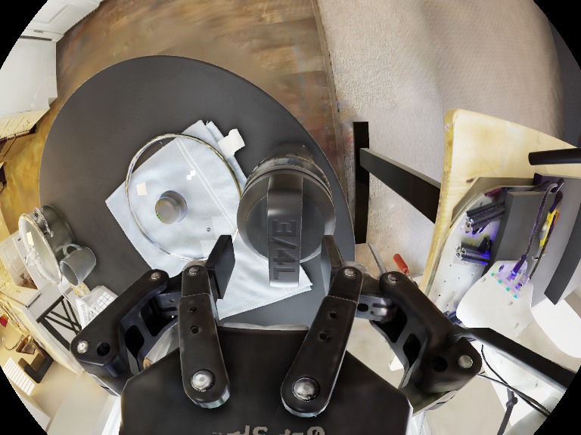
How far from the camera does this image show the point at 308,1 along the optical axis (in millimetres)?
767

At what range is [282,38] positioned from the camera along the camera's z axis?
0.86 meters

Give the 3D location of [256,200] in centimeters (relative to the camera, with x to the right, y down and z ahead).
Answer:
(-2.3, -1.1, 15.0)

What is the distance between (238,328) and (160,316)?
5.4cm

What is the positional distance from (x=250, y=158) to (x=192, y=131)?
118mm

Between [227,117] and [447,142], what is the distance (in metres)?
0.37

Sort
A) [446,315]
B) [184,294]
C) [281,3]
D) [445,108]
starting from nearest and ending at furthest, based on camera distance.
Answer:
[184,294] < [446,315] < [281,3] < [445,108]

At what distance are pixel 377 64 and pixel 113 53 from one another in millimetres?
1577

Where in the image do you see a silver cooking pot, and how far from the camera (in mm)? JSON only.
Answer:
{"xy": [46, 218], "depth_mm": 374}

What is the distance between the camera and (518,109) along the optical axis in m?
0.88

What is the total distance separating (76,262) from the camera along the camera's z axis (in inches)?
16.06

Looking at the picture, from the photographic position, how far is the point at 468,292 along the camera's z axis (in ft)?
1.06

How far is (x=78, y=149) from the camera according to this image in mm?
360

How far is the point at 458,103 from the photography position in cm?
93.8

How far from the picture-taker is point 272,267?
135 mm

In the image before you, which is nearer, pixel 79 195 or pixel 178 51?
pixel 79 195

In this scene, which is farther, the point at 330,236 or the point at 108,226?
the point at 108,226

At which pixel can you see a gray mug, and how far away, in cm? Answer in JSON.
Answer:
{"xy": [82, 257], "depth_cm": 43.7}

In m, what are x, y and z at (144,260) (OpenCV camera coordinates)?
(-0.375, 0.111, 0.484)
